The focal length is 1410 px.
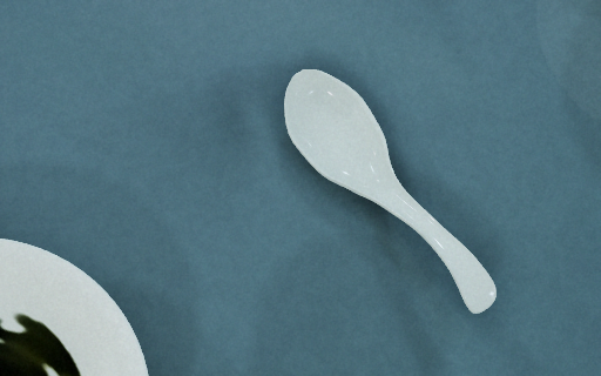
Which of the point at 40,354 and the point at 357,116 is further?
the point at 357,116

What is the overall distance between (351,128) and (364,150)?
0.010 meters

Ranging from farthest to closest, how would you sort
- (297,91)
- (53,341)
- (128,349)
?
(297,91) → (53,341) → (128,349)

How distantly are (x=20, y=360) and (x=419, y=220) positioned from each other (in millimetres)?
149

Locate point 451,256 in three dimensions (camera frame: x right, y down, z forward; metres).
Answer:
(0.053, 0.024, 0.494)

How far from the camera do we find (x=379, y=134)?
0.529 metres

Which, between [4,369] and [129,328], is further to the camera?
[4,369]

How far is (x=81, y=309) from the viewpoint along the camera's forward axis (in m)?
0.465

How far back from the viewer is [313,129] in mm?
534

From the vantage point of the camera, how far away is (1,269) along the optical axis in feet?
1.534

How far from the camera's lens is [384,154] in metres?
0.526

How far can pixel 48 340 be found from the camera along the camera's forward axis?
48.4cm

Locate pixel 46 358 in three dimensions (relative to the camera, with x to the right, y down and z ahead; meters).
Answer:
(-0.088, 0.059, 0.486)

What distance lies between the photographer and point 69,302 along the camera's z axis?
467 mm

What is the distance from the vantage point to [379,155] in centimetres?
52.8

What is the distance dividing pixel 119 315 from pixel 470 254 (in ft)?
0.411

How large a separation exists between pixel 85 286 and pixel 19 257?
0.95 inches

